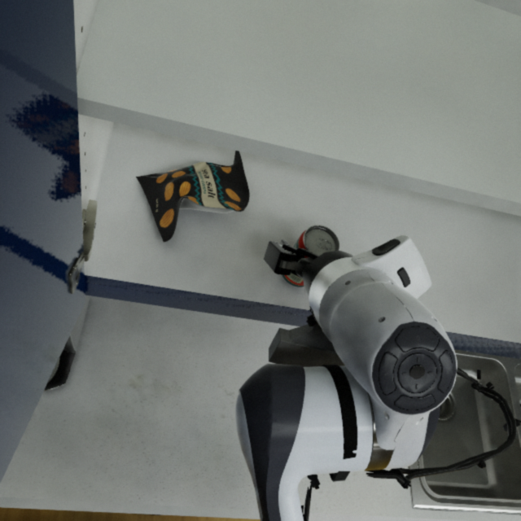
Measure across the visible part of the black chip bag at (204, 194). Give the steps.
Real span ≈ 15.0 cm
Edge pixels: (151, 209), (247, 184)
Span in pixels = √((247 - 151)² + (209 - 184)²) = 99 px
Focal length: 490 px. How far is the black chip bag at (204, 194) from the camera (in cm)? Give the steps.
Distance = focal length × real span / span in pixels = 490 × 15.0 / 99 = 74.2 cm
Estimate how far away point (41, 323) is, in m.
0.510
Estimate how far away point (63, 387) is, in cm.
119.0
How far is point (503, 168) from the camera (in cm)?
50.3
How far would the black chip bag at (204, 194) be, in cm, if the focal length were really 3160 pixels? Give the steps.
Distance = focal length × real span / span in pixels = 3160 × 15.0 / 99 = 478.8 cm
